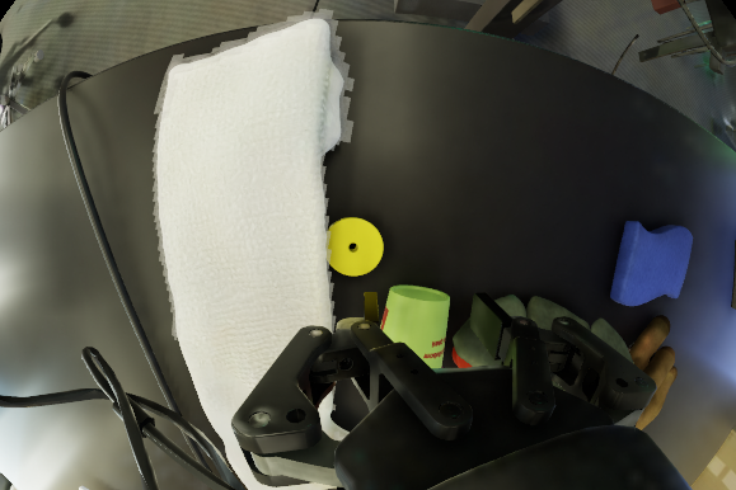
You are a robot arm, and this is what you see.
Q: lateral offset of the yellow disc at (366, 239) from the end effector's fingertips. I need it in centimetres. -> 3.2 centimetres left.
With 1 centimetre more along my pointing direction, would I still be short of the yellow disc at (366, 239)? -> Yes.
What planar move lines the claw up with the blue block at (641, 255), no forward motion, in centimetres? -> 19.2 centimetres right; 2.7 centimetres up.
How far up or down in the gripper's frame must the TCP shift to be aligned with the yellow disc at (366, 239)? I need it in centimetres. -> 3.3 centimetres up.
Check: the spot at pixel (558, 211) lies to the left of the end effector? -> No.
